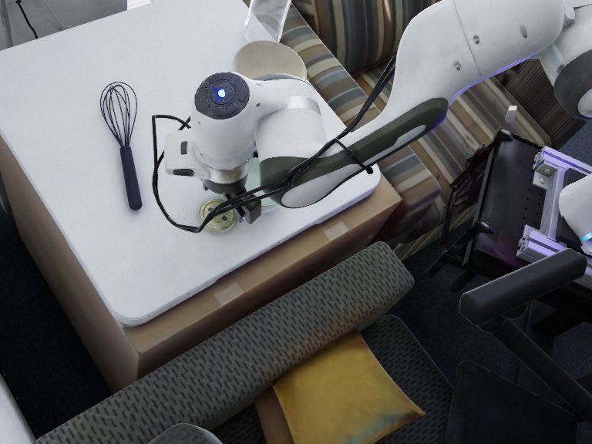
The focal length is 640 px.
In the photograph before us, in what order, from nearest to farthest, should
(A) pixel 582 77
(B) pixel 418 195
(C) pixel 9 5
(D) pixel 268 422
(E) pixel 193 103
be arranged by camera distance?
(A) pixel 582 77
(E) pixel 193 103
(D) pixel 268 422
(B) pixel 418 195
(C) pixel 9 5

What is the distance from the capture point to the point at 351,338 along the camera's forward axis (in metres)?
1.232

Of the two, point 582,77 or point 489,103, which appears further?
point 489,103

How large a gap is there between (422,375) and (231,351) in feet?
1.568

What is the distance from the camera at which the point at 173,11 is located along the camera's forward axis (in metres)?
1.375

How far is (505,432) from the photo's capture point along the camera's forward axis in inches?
52.70

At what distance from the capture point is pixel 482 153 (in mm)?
1368

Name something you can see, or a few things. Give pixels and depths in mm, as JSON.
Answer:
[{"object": "black whisk", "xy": [129, 170], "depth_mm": 1135}]

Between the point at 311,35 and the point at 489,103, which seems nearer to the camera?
the point at 311,35

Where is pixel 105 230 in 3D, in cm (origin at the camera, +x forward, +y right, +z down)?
(110.0, -33.0, 1.4)

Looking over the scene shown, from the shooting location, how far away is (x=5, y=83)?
1.190 m

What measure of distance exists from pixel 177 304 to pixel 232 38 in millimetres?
608

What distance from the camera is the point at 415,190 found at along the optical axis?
1.372 meters

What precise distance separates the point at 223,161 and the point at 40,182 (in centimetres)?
41.5

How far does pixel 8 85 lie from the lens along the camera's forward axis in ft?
3.907

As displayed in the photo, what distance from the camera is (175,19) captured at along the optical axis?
1.365m

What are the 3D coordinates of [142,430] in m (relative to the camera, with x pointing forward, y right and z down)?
(1.010, -0.243, 0.331)

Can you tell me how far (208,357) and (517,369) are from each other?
1.092 meters
